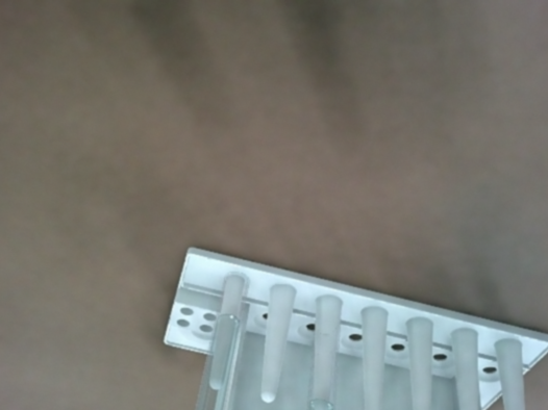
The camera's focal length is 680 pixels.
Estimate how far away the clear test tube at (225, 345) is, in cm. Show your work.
True size ≈ 1.4 cm
Endpoints: (209, 342), (236, 348)
Size in pixels = √((236 - 209)² + (348 - 342)²) = 28 px
Depth = focal length × true size / size in pixels = 680 × 1.4 / 28 = 34.0 cm
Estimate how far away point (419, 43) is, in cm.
27.1
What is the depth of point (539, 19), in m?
0.26
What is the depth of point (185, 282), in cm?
40.1
